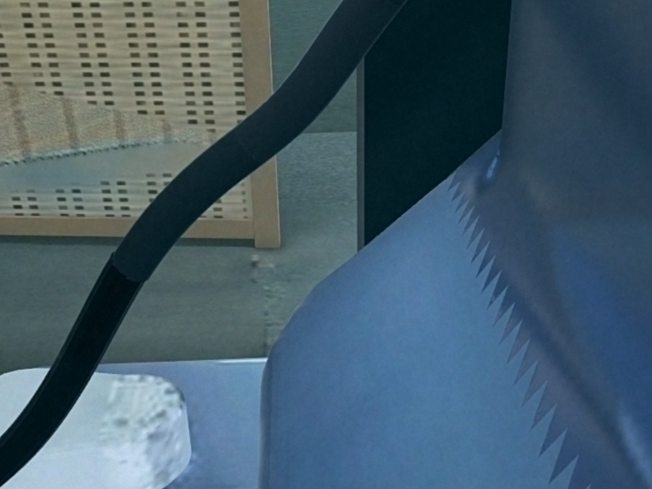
So how far away from us is point (550, 48) in this picture? Reply in plain English. Answer: In camera coordinates, point (550, 48) has a depth of 20.5 centimetres.
Looking at this photo, what's the depth of point (577, 37)? Reply in plain English. Answer: Point (577, 37) is at a depth of 18.5 centimetres.
What's the camera depth reading for point (275, 240)? Reply in plain English. Answer: Point (275, 240) lies at roughly 143.3 centimetres from the camera.
quick check: point (500, 1) or point (273, 217) closer to cam? Reply in plain English. Answer: The nearer to the camera, of point (500, 1) and point (273, 217), is point (500, 1).
closer one? point (417, 59) / point (556, 120)
Reply in plain English. Answer: Of the two, point (417, 59) and point (556, 120), the one nearest the camera is point (556, 120).
In three-dimensional space, how far apart are point (500, 1) and point (550, 48)? Reply in plain English. Answer: The Euclidean distance from point (500, 1) to point (550, 48) measures 15.4 centimetres.
